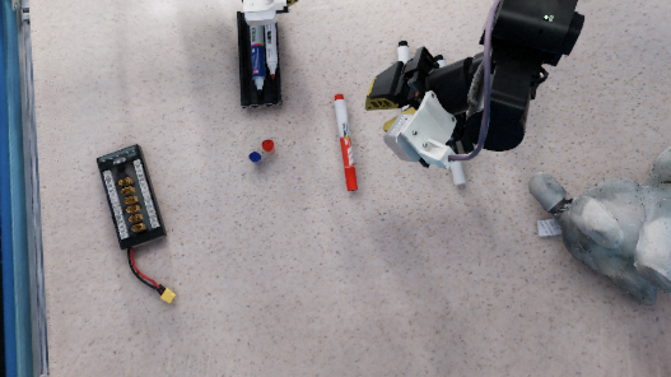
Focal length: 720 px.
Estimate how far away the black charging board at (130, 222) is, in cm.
105.8
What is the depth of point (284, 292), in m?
1.008
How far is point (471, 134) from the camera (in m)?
0.736
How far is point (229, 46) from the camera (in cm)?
110.8
